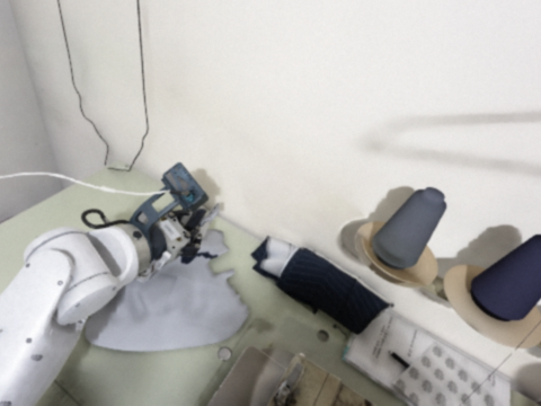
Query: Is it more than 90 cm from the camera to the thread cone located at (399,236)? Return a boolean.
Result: false
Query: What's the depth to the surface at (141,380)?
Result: about 58.1 cm
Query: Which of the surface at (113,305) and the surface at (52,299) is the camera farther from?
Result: the surface at (113,305)
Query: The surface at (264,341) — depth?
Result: about 68.4 cm
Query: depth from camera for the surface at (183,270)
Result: about 74.6 cm
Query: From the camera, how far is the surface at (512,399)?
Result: about 70.5 cm
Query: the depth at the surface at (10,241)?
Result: about 72.7 cm
